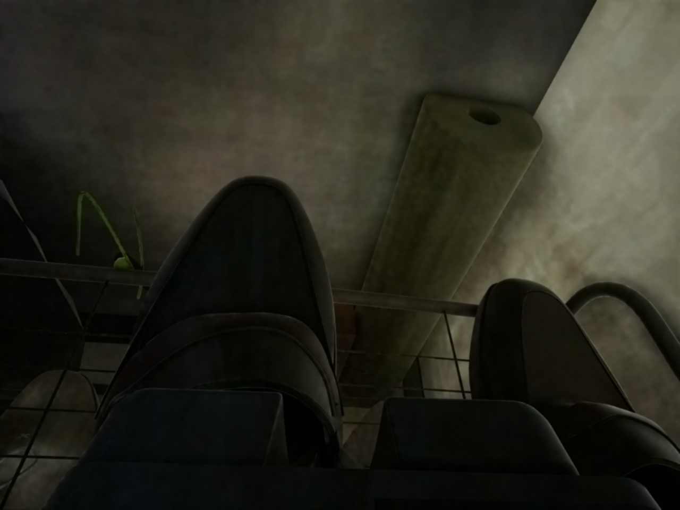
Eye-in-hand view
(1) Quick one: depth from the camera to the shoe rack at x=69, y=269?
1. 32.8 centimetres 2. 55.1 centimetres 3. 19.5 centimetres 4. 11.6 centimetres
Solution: 1
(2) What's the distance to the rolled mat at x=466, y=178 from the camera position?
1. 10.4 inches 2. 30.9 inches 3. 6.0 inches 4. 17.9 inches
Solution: 4
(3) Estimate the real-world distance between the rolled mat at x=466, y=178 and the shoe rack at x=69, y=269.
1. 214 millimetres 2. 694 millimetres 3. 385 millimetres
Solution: 3
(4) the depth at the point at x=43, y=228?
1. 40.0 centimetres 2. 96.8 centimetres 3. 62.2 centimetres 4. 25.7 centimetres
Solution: 3
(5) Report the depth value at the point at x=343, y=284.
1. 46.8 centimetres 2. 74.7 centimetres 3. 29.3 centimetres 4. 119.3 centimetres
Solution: 2
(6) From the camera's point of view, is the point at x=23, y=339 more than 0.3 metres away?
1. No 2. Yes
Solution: 2
